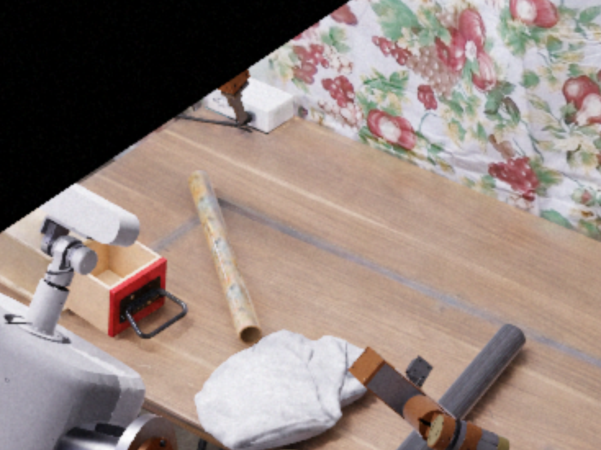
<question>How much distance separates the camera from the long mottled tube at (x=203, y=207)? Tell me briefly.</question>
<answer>About 14.4 feet.</answer>
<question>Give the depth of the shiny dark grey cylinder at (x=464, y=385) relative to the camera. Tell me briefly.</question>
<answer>13.1 feet or so.</answer>
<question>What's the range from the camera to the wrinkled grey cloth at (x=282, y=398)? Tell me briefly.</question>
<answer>13.0 feet or so.</answer>
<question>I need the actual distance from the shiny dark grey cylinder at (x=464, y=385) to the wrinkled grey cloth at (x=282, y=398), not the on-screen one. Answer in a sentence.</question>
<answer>I'd say 0.9 feet.</answer>
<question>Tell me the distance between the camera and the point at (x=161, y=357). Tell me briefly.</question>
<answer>Close to 13.6 feet.</answer>
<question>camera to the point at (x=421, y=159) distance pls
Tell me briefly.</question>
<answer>Approximately 14.9 feet.</answer>
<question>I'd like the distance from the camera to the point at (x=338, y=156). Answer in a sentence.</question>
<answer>I'd estimate 15.0 feet.</answer>
